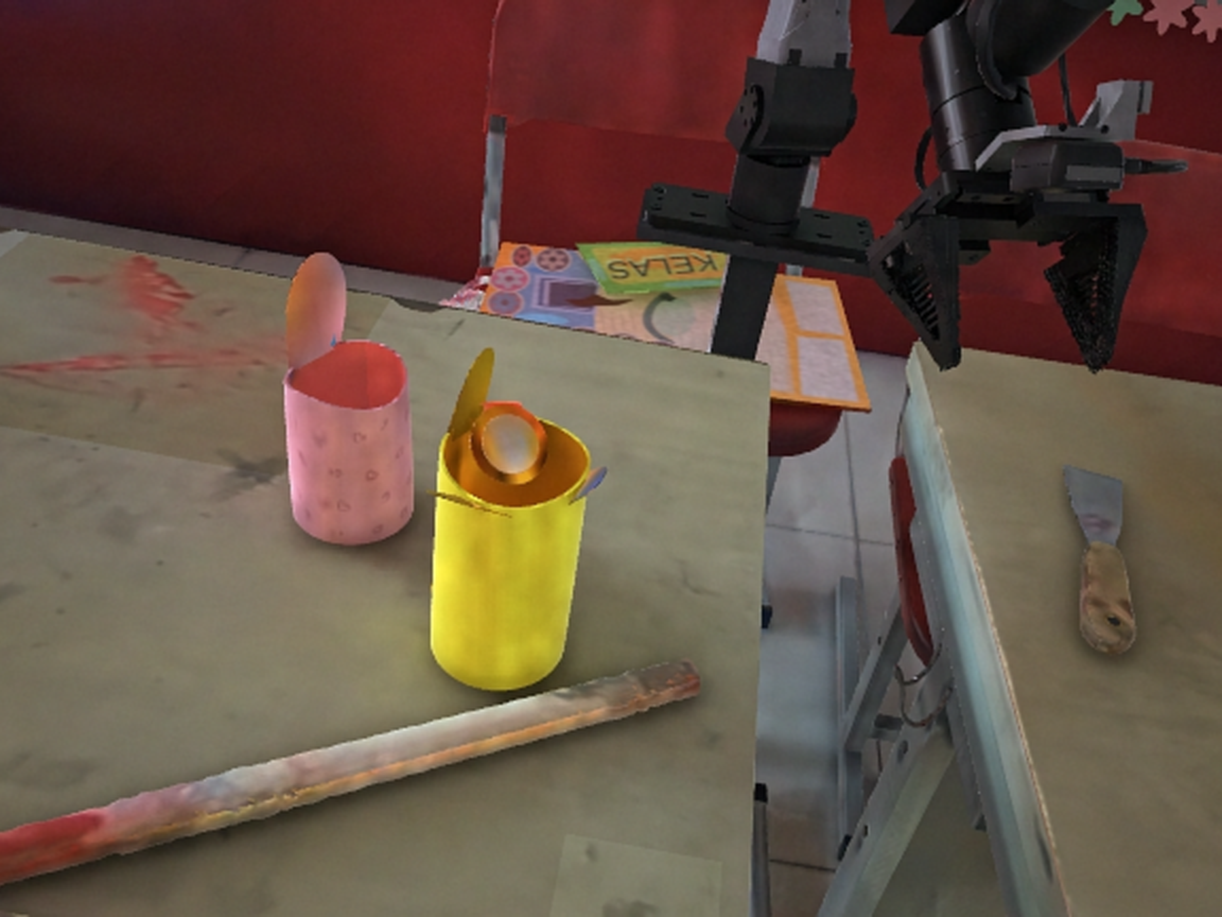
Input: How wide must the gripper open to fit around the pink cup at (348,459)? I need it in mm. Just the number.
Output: 62
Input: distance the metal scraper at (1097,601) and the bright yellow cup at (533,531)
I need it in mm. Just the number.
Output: 343
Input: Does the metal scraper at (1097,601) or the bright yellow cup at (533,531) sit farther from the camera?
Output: metal scraper
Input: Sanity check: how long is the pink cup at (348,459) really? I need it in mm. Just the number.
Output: 152
